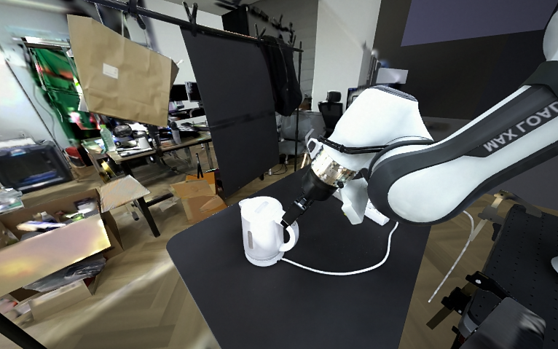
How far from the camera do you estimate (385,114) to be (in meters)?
0.250

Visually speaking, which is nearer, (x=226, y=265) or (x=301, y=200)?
(x=301, y=200)

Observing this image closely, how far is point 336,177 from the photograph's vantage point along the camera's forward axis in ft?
1.065

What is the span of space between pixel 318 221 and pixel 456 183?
0.567 metres

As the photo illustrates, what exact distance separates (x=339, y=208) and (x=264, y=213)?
436 mm

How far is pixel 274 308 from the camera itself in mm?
446

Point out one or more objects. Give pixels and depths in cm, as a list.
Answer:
- white kettle [260,223]: 47.4 cm

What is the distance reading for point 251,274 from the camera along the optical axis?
1.731ft

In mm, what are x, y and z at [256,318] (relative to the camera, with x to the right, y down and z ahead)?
(-55, 348, 428)

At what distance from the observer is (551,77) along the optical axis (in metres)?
0.143

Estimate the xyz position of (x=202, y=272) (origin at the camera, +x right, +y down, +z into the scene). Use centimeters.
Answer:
(-23.1, 29.6, 53.7)

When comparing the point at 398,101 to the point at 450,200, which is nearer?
the point at 450,200

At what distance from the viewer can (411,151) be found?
0.211 metres

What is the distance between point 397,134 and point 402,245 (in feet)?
1.683

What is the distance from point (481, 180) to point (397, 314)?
0.426 m

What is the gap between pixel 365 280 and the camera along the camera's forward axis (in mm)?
503

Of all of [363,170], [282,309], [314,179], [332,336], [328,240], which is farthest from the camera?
[363,170]

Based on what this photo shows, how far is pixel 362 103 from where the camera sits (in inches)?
10.44
